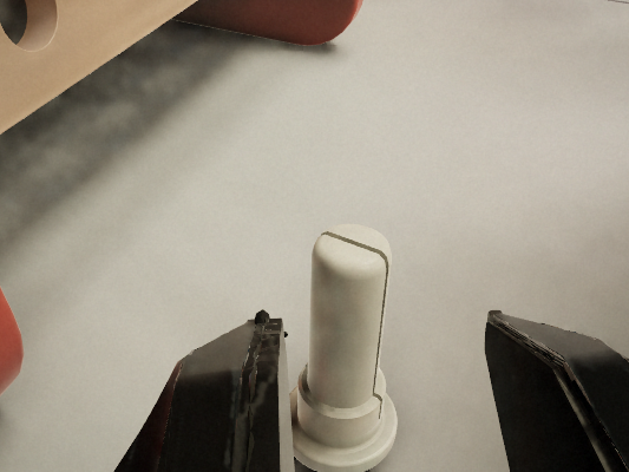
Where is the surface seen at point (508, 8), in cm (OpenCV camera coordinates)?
(10.5, -12.3, 39.6)

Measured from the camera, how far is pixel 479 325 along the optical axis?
0.207 m

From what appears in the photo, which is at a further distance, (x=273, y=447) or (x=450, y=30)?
(x=450, y=30)

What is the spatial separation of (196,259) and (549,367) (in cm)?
16.3

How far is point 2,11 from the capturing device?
0.371 m

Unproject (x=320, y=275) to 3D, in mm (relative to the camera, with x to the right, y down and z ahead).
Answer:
(1, 8, 140)

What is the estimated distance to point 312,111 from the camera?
300 millimetres

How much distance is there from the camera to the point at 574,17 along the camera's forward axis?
15.34 inches

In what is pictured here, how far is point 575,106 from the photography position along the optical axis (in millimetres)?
311

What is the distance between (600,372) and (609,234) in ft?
0.604

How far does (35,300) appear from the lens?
21.0 centimetres

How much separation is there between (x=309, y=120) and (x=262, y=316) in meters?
0.202

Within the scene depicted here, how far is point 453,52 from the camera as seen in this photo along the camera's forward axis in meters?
0.350

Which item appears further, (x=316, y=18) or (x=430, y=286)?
(x=316, y=18)

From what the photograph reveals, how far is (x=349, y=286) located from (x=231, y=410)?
72mm

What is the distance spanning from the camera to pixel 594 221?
0.247 m

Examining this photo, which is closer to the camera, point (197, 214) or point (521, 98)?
point (197, 214)
